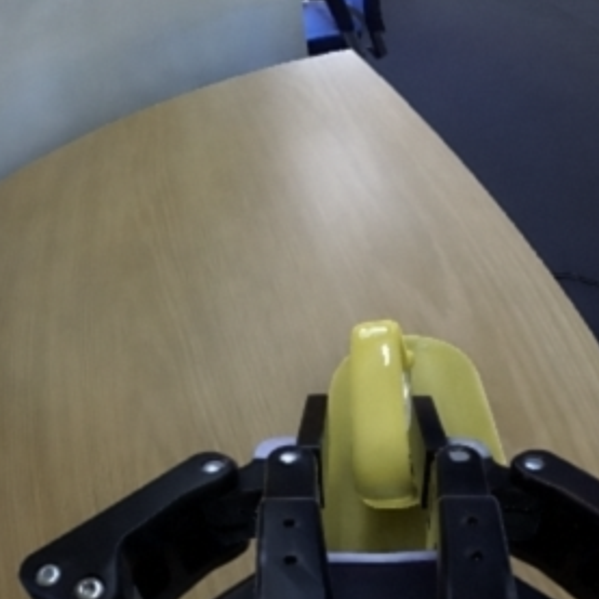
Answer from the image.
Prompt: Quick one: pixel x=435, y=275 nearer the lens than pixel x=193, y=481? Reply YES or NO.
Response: NO.

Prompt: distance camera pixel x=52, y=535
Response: Around 220 millimeters.

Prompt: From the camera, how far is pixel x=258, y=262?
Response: Around 310 millimeters.

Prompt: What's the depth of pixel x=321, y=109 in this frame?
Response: Around 412 millimeters.

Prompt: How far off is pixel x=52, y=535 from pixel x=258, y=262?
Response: Around 252 millimeters.

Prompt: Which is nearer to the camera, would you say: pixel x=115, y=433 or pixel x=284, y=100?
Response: Pixel x=115, y=433.

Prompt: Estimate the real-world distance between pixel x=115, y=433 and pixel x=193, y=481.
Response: Around 203 millimeters.

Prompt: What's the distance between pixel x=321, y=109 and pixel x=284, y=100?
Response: Around 50 millimeters.

